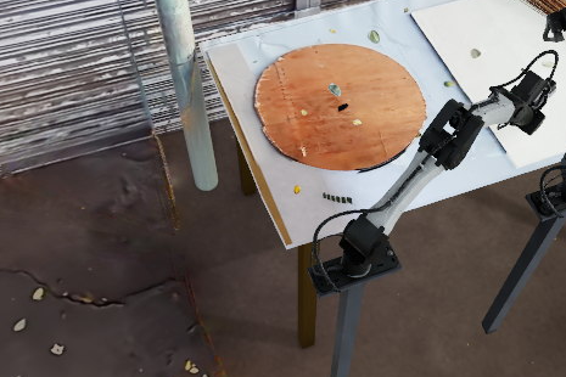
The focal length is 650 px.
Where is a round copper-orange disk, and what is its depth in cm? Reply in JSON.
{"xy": [396, 103], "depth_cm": 183.7}
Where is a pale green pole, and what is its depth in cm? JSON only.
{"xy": [177, 48], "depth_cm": 190.5}
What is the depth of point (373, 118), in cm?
180.0
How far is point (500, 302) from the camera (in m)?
2.18
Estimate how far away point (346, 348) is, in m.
1.88
